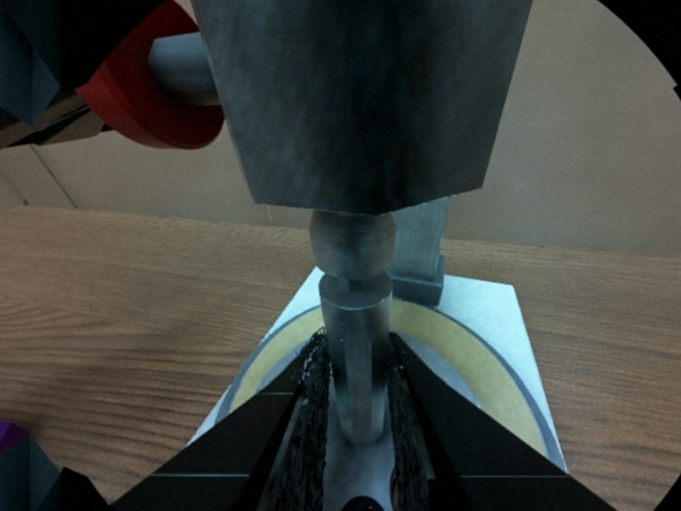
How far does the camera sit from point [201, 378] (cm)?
22.2 centimetres
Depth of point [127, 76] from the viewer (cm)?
4.1 centimetres
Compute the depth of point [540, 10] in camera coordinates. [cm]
23.3 centimetres
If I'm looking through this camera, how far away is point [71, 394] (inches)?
8.7 inches
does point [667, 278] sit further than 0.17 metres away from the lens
yes
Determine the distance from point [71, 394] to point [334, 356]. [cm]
28.7 centimetres
